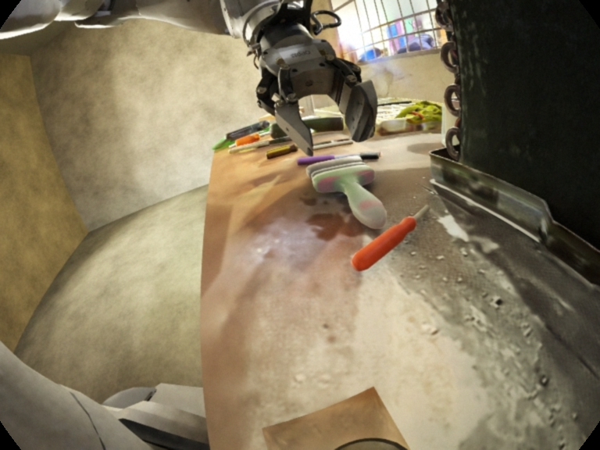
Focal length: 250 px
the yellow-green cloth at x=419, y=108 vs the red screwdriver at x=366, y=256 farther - The yellow-green cloth
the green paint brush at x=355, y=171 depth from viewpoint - 0.290 m
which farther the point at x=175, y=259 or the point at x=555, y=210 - The point at x=175, y=259
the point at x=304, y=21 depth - 0.202 m
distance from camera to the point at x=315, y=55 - 0.193 m
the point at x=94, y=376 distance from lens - 0.810 m
